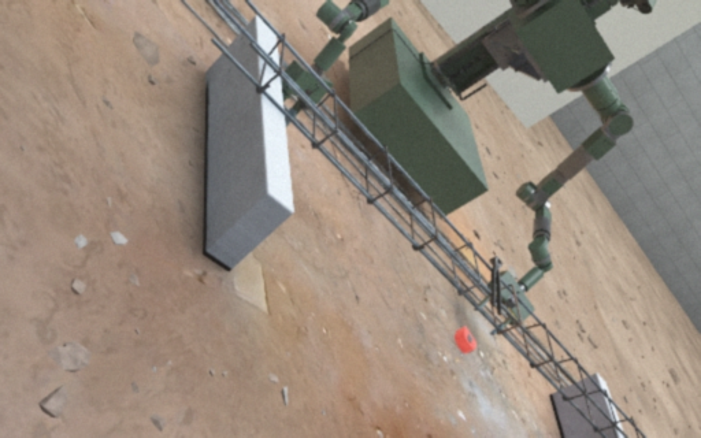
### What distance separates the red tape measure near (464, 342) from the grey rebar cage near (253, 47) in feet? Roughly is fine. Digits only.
4

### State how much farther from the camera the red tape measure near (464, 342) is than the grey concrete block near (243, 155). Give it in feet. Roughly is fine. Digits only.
3

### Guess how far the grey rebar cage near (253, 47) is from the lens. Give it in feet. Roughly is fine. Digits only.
5

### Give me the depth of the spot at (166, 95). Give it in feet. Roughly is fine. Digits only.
5

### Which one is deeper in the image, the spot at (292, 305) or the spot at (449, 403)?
spot at (449, 403)

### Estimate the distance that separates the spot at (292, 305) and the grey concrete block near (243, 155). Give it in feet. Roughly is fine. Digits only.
1

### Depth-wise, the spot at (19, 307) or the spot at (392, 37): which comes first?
spot at (19, 307)

